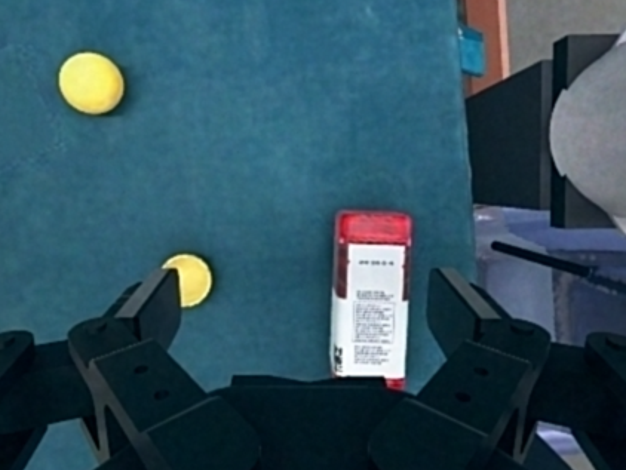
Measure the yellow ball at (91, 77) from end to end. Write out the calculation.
Real span ≈ 4.8 cm
Edge pixels: (91, 53), (91, 112)
Apparent span = 112 - 53 = 59 px
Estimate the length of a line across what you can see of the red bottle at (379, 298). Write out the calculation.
Real span ≈ 6.1 cm
Edge pixels: (332, 297), (407, 300)
Apparent span = √((407 - 332)² + (300 - 297)²) = 75 px
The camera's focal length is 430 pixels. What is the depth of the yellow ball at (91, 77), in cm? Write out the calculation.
Depth = focal length · real span / apparent span = 430 · 4.8 / 59 = 35.0 cm
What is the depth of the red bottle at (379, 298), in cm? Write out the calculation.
Depth = focal length · real span / apparent span = 430 · 6.1 / 75 = 35.0 cm
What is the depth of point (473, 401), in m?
0.069
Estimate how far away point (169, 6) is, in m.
0.394
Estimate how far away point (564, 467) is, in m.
0.577
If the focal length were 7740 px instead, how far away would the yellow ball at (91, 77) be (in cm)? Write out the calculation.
Depth = focal length · real span / apparent span = 7740 · 4.8 / 59 = 629.7 cm
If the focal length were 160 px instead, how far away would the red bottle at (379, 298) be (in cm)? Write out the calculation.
Depth = focal length · real span / apparent span = 160 · 6.1 / 75 = 13.0 cm
